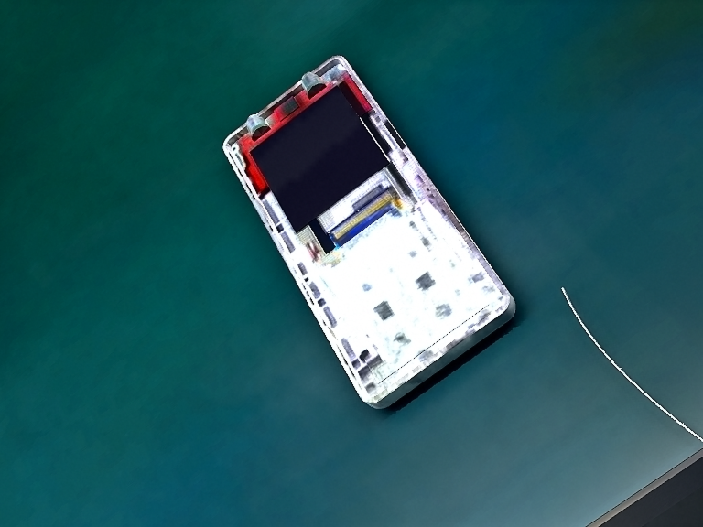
The distance between the lens and the partly assembled phone at (x=362, y=179) is 410 mm.
For pixel (x=700, y=177) versus pixel (x=358, y=123), the deeper object is pixel (x=358, y=123).
The real-world distance between pixel (x=358, y=123) and the partly assembled phone at (x=362, y=179) is approximately 24 mm.
